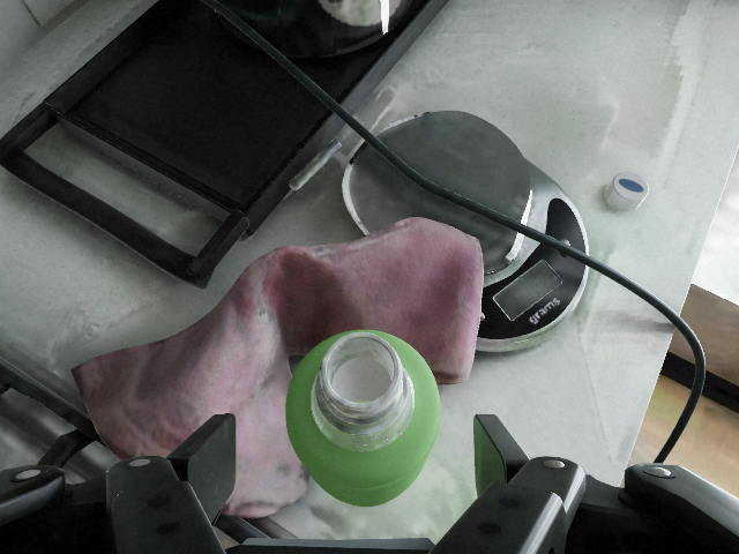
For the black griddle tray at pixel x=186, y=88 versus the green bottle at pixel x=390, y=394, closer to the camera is the green bottle.
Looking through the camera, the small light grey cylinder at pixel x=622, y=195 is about 42.3 centimeters away.
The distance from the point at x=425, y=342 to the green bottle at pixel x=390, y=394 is 18.9 centimeters.
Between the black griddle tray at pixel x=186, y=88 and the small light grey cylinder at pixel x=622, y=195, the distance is 38.5 centimeters.
